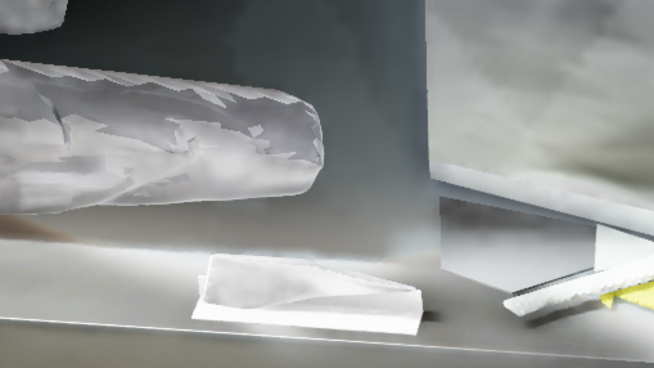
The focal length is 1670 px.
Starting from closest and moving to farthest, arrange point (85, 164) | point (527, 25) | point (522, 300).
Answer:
1. point (522, 300)
2. point (85, 164)
3. point (527, 25)

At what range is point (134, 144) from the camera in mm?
587

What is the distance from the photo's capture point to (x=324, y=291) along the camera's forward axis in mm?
577

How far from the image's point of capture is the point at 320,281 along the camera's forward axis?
573mm

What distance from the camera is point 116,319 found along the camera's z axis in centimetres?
59.1

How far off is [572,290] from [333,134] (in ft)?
0.488

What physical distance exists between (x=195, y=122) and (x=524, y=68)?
161mm

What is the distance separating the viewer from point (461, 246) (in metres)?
0.607

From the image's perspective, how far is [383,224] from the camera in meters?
0.625

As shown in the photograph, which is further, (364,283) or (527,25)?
(527,25)

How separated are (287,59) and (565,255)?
7.47 inches

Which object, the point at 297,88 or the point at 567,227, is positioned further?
the point at 297,88

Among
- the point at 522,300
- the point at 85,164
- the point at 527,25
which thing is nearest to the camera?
the point at 522,300

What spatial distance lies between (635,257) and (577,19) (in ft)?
0.466

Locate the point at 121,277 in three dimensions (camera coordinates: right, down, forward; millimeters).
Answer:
(-75, 34, 612)

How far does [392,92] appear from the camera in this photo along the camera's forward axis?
70.5cm

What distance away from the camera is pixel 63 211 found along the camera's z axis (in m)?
0.651

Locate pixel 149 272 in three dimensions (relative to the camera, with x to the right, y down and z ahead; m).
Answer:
(-0.065, 0.032, 0.613)

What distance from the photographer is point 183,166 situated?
1.952 ft

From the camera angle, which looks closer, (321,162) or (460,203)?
(321,162)

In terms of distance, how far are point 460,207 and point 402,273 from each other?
4.3cm

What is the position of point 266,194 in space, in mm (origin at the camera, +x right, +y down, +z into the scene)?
(-22, 4, 600)

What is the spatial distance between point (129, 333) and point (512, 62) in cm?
20.0
